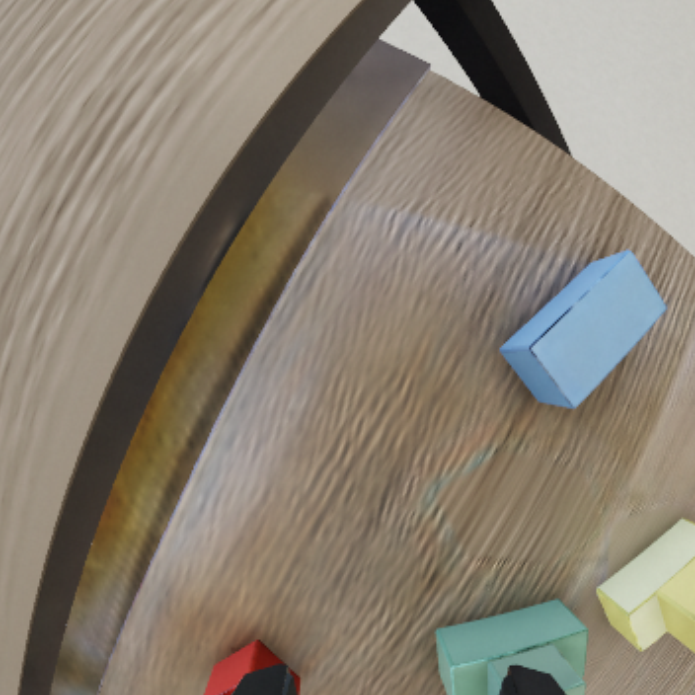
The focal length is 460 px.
> Which is closer: the long yellow block near (638, 597), the yellow cube near (688, 605)?
[A] the yellow cube
[B] the long yellow block
[A] the yellow cube
> Which is closer: the spot at (421, 648), the blue block near (626, 303)?
[A] the spot at (421, 648)
[B] the blue block near (626, 303)
[B] the blue block near (626, 303)
> Give me the direct distance from the long green block near (468, 652) to the blue block near (626, 303).
[A] 9.6 centimeters
[B] 14.9 centimeters
[B] 14.9 centimeters
> Tell me which of the spot at (692, 518) and the long green block near (468, 652) sits nearer to the lens.
[A] the long green block near (468, 652)
[B] the spot at (692, 518)
[A] the long green block near (468, 652)
> Depth of the spot at (143, 573) from the viewer?
[A] 8.1 centimeters
[B] 16.2 centimeters
[B] 16.2 centimeters
